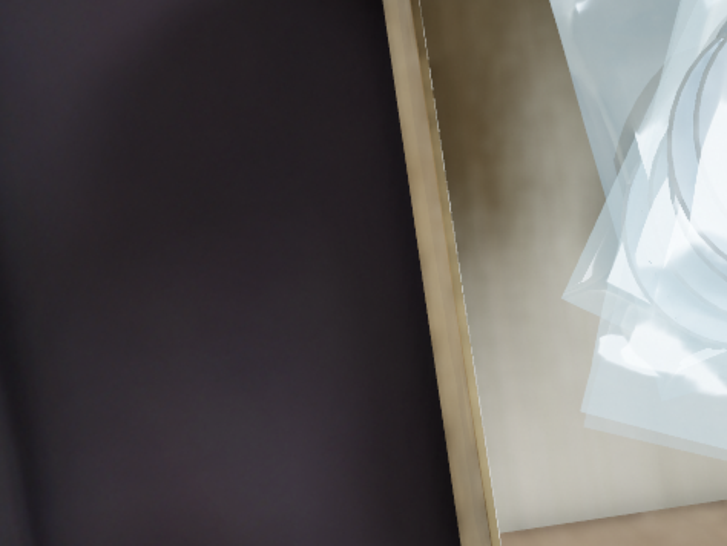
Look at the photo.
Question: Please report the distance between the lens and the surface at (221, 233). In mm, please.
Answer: 220

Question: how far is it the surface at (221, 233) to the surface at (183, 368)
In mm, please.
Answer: 43

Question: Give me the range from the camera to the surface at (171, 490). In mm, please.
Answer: 214

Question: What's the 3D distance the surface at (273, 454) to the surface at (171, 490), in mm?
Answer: 33

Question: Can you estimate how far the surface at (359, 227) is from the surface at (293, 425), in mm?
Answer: 65

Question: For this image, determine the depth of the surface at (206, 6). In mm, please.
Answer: 225

